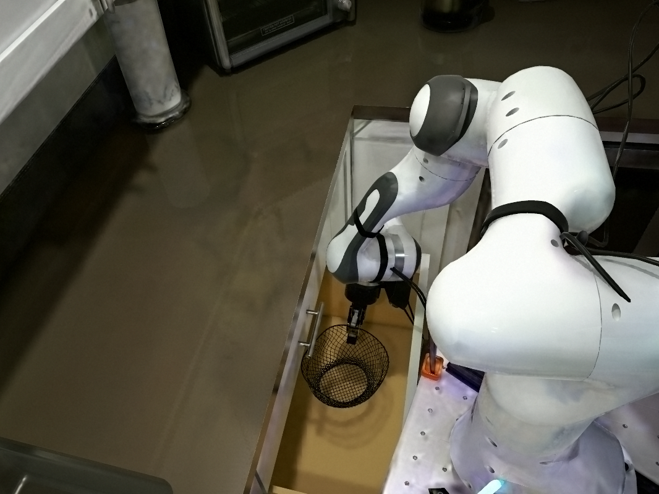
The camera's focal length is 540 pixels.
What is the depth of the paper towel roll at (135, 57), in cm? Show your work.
True size ≈ 12.5 cm
Endpoints: (118, 62), (169, 48)
Size in the image = √((169 - 118)² + (62 - 48)²) = 53 px
Depth = focal length · true size / size in the image = 540 · 12.5 / 53 = 127.4 cm
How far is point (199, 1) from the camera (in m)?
1.38
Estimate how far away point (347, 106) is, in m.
1.34
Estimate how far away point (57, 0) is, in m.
0.75
